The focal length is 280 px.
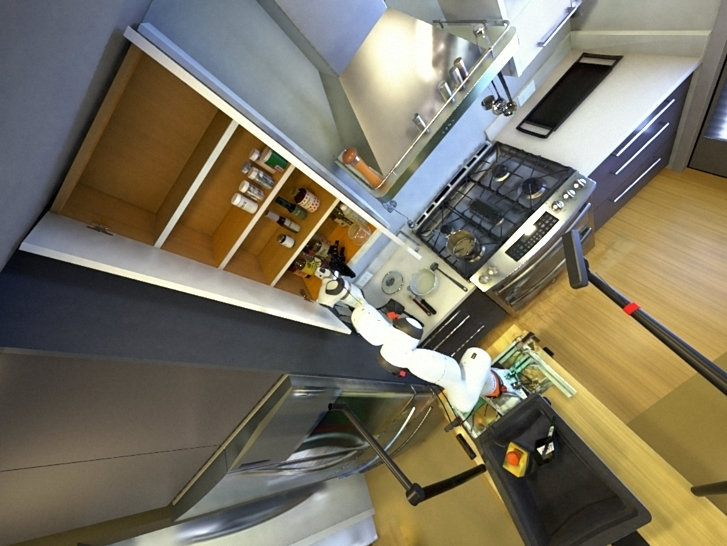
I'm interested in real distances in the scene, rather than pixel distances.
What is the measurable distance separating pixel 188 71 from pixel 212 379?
2.988 ft

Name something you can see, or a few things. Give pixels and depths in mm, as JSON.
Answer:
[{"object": "counter drawer", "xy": [483, 309], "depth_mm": 1924}, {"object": "cupboard door", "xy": [135, 265], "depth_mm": 801}, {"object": "black griddle tray", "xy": [578, 80], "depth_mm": 1585}]

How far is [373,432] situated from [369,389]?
0.458 meters

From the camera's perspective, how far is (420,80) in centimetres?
105.3

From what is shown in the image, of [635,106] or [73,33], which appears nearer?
[73,33]

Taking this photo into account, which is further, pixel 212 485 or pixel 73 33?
pixel 212 485

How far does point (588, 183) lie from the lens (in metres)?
1.395

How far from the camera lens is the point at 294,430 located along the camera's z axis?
3.769 feet

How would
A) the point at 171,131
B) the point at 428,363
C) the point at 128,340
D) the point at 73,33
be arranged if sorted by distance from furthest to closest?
1. the point at 171,131
2. the point at 428,363
3. the point at 128,340
4. the point at 73,33

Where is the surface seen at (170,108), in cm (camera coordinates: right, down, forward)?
(-70.8, -60.2, 101.6)

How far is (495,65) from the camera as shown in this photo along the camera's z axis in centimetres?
100.4

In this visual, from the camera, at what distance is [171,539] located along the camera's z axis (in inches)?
56.33

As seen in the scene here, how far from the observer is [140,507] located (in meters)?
1.145

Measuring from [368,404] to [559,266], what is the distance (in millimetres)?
1453

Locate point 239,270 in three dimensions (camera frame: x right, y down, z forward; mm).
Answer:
(-579, -12, 1297)

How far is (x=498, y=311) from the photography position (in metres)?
2.067

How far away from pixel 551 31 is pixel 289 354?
1.782 metres

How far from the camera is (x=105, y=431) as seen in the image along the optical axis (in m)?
0.807
